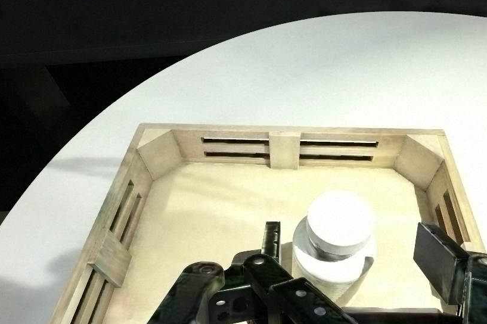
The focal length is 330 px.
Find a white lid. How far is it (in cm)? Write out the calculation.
Location: (336, 225)
Edge pixels: (307, 214), (373, 230)
Size in the image = sqrt((373 - 307)**2 + (230 - 214)**2) = 68 px
Actual size ~ 3.9 cm
Depth = focal length * actual size / size in the image = 330 * 3.9 / 68 = 18.9 cm
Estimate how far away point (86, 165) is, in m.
0.37
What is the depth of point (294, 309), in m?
0.09
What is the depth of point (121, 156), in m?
0.37
